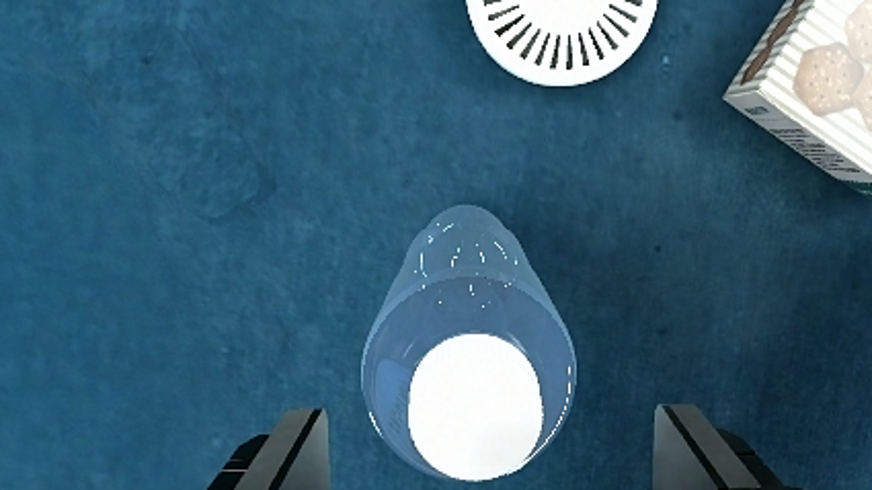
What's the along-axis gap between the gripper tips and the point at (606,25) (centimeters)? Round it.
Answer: 23 cm.
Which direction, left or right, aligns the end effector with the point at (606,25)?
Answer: Right.
